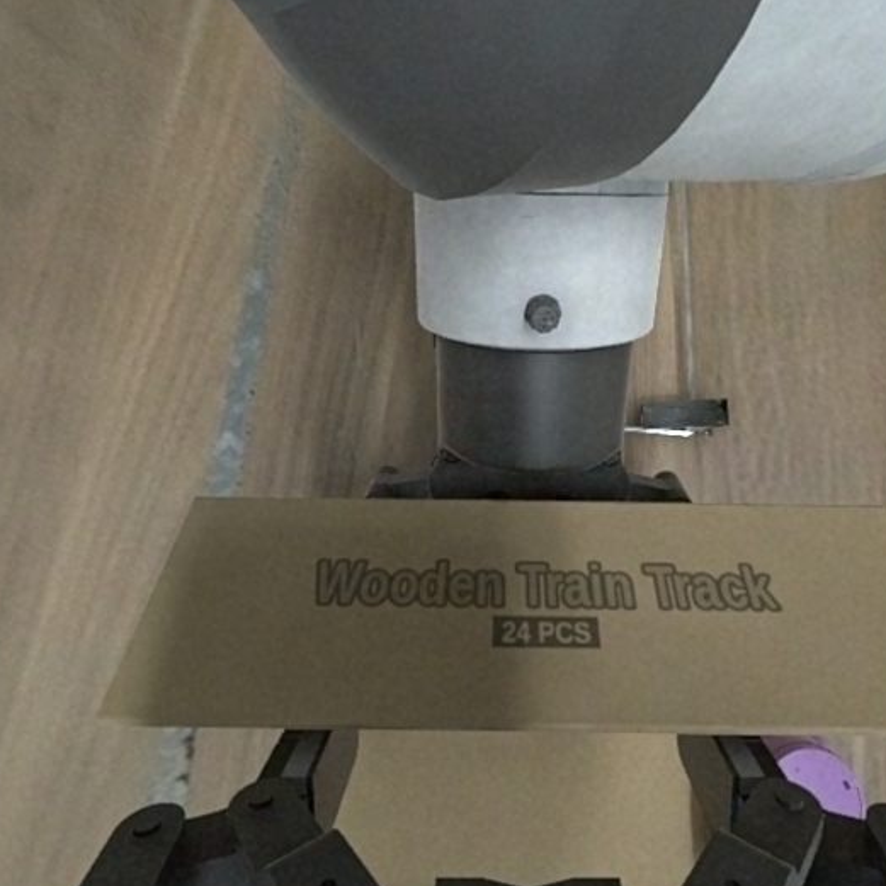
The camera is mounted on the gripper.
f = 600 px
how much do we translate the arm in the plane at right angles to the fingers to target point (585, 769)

Translate 1.6 inches to the right and 5.0 inches down.

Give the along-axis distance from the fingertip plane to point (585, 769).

Approx. 5.2 inches.

